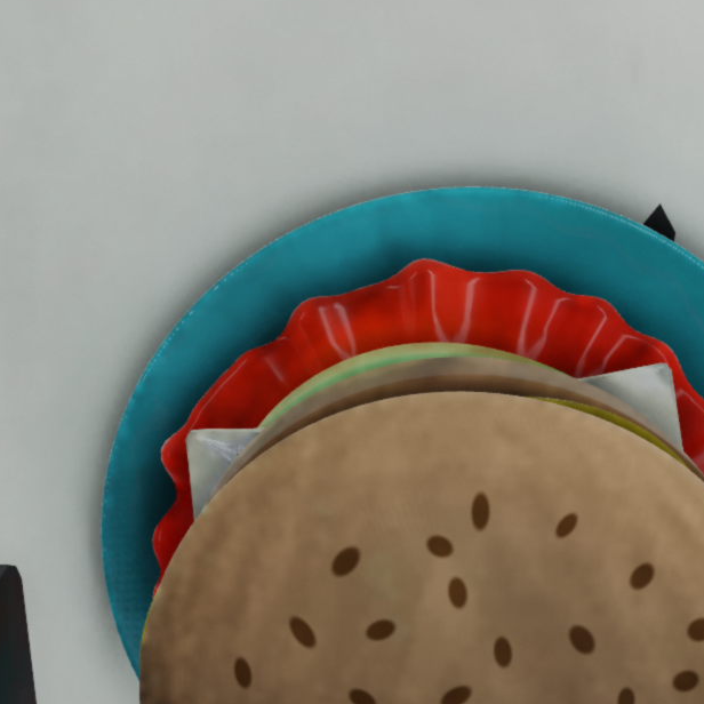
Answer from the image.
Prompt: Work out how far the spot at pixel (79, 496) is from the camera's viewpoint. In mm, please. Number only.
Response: 186

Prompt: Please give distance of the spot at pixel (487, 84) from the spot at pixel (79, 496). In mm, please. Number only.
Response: 80

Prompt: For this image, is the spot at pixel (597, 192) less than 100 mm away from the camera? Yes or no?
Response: no

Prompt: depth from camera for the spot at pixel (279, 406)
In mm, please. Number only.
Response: 155

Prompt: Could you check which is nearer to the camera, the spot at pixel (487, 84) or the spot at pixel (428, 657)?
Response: spot at pixel (428, 657)

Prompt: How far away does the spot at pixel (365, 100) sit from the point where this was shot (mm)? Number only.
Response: 169

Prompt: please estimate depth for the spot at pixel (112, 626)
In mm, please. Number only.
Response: 192

